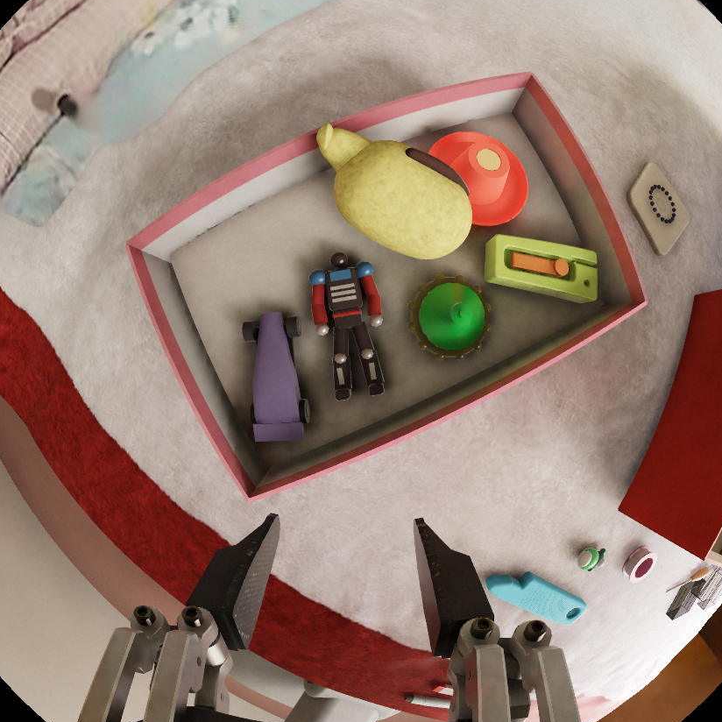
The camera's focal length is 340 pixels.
Question: What distance is the purple toy car at column 287, row 415 from the camera at?
Answer: approx. 7.0 in

Question: Along the viewing direction, how far away is the lime green toy at column 527, row 266?
Answer: approx. 6.6 in

Question: What distance separates the purple toy car at column 287, row 415 from the lime green toy at column 527, row 266?
Answer: approx. 6.2 in

Question: What depth would a depth sensor at the camera report for the surface at column 430, row 333?
Answer: approx. 6.9 in

Question: In three-dimensional space, how far apart are the surface at column 528, row 253 and the surface at column 445, row 224?
Answer: approx. 2.7 in

Question: the depth at the surface at column 376, row 126?
Answer: approx. 6.1 in

